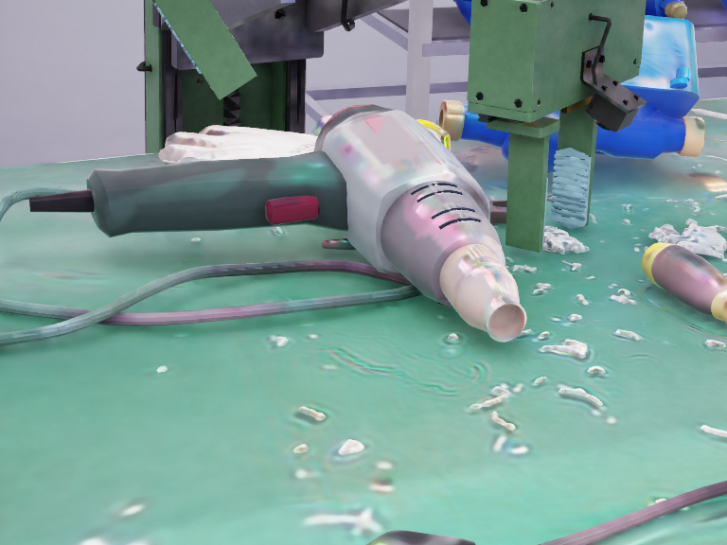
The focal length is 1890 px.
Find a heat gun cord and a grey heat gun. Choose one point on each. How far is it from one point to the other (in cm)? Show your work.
Heat gun cord: pixel (74, 323), depth ~ 101.3 cm
Grey heat gun: pixel (381, 188), depth ~ 108.8 cm
Offset in the image plane ~ 18.2 cm
Depth offset = 108.8 - 101.3 = 7.5 cm
Straight-line distance = sqrt(offset in the image plane**2 + depth offset**2) = sqrt(18.2**2 + 7.5**2) = 19.7 cm
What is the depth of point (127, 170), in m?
1.14
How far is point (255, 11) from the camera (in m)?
1.46
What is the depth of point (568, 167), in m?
1.21
